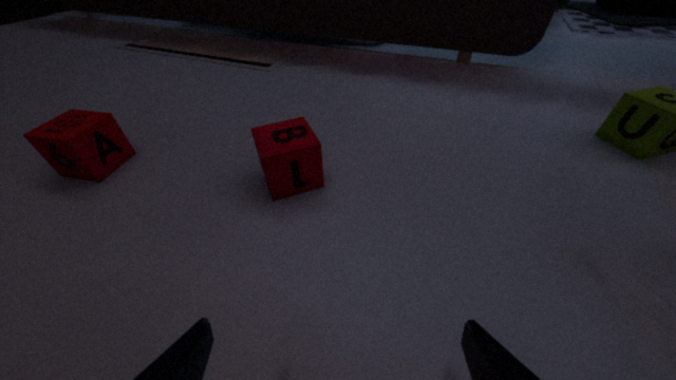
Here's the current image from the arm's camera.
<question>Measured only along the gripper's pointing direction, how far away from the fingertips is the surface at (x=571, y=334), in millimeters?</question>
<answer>53</answer>
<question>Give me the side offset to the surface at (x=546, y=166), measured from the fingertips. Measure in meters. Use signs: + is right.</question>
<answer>0.212</answer>
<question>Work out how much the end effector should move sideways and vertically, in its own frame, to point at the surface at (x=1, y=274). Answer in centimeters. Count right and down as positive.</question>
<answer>[-25.1, 5.8]</answer>
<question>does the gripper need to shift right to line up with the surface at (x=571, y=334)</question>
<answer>Yes.</answer>
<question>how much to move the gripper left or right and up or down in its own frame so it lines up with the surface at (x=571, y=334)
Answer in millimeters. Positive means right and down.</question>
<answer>[142, 65]</answer>
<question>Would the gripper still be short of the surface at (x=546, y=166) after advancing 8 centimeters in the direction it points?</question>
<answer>Yes.</answer>
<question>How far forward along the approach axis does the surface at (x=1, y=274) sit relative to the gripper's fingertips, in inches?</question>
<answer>3.9</answer>
